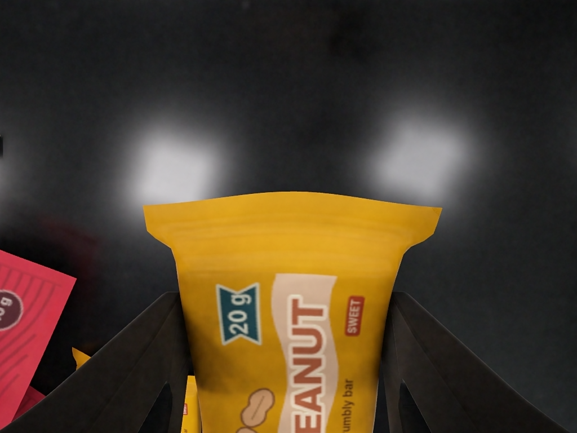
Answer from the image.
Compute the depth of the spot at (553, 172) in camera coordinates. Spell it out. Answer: One hundred seventy-five millimetres
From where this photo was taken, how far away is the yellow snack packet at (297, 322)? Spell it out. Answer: Seventy-five millimetres
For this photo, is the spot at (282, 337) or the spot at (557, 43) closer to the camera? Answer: The spot at (282, 337)
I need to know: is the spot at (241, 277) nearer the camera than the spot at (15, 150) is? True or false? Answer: True
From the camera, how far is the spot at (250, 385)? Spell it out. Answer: Eighty-three millimetres
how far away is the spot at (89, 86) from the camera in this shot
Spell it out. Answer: One hundred sixty millimetres
